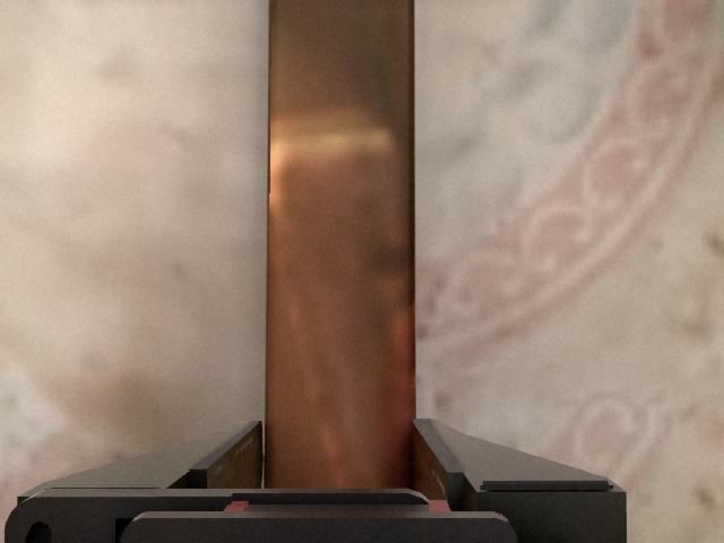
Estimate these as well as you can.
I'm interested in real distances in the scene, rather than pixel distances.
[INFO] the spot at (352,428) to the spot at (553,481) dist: 7.6 cm.
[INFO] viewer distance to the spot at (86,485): 12.6 cm.
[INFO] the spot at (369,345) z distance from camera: 19.2 cm.
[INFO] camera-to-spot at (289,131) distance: 19.5 cm.
